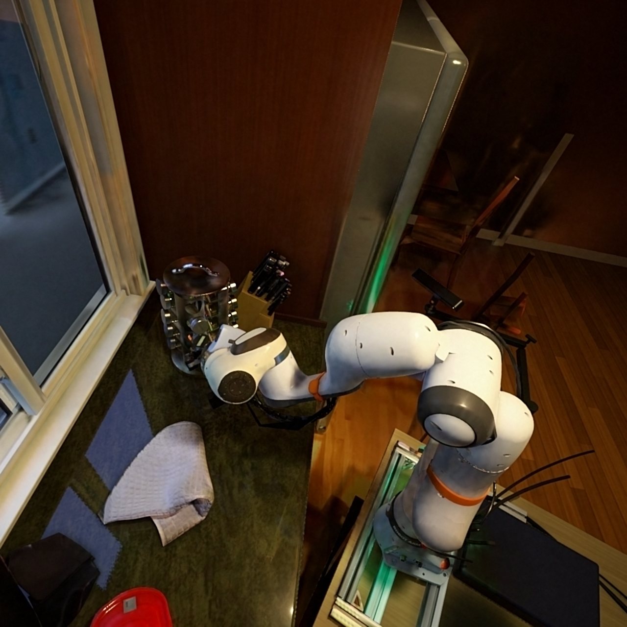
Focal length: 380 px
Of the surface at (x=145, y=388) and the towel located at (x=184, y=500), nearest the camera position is the towel located at (x=184, y=500).
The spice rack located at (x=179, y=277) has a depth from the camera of 980 mm.
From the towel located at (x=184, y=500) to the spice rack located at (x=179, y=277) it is 531 mm.
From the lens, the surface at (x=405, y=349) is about 562 mm away.
